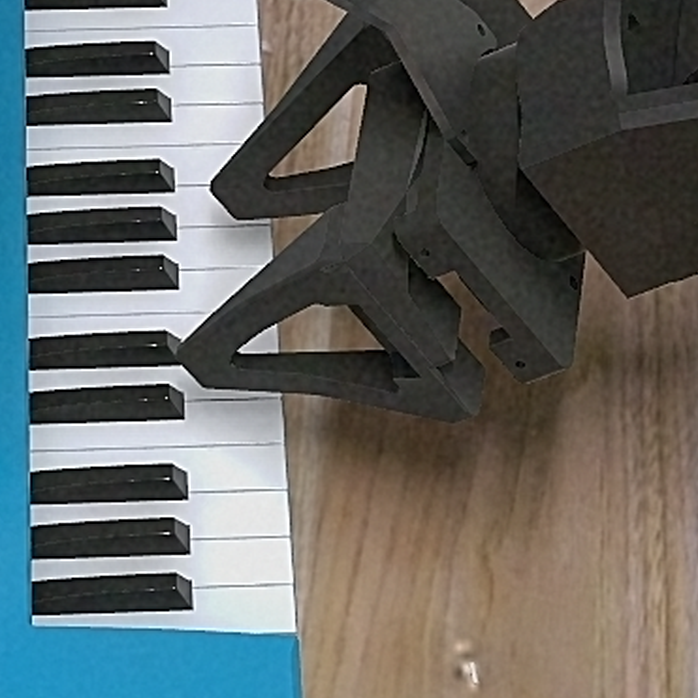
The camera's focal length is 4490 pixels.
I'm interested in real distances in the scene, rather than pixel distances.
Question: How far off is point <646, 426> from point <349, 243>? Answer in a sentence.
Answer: Measured in 3D, the distance from point <349, 243> to point <646, 426> is 148 mm.

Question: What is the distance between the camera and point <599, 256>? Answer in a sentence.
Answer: The image puts point <599, 256> at a depth of 1135 mm.

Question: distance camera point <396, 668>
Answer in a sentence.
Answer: The range from the camera to point <396, 668> is 1177 mm.

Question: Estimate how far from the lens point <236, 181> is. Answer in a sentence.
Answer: Point <236, 181> lies at roughly 1227 mm from the camera.

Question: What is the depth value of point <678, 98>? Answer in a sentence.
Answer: The image puts point <678, 98> at a depth of 1099 mm.

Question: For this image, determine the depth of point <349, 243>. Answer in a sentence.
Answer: The estimated depth of point <349, 243> from the camera is 1124 mm.

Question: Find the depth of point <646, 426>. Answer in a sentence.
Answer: The distance between the lens and point <646, 426> is 1237 mm.

